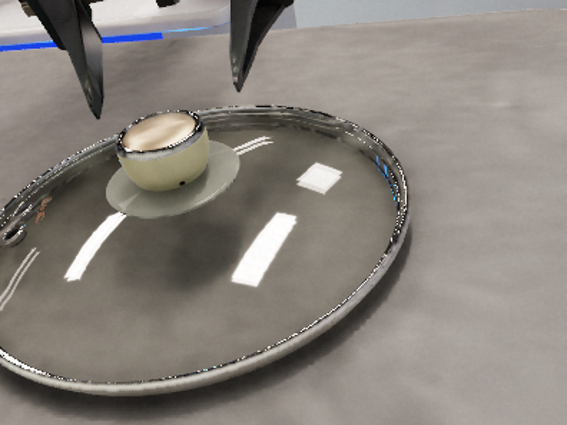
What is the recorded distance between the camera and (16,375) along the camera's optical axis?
306 mm

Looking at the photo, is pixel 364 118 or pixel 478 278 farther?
pixel 364 118

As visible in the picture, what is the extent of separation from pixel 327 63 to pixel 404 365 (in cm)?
29.4

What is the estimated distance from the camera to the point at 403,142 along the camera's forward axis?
410mm

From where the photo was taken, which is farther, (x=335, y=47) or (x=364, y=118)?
(x=335, y=47)

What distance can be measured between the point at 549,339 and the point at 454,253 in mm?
61

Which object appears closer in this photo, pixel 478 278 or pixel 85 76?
pixel 478 278

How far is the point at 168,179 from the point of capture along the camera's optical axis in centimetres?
33.2

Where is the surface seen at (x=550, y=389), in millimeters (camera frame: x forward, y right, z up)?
(258, 93, -62)

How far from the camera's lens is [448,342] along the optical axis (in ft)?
0.928

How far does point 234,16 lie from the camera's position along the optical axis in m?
0.367

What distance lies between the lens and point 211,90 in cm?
51.7

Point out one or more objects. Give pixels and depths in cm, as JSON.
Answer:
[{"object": "clear glass lid", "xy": [242, 243], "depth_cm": 31.1}]

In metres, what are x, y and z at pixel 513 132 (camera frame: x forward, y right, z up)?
(0.399, 0.126, 0.044)

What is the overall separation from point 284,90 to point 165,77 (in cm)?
11.4

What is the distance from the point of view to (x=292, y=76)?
1.676 feet

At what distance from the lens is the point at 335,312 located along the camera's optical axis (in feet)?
0.950

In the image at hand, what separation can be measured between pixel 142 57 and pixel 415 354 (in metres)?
0.409
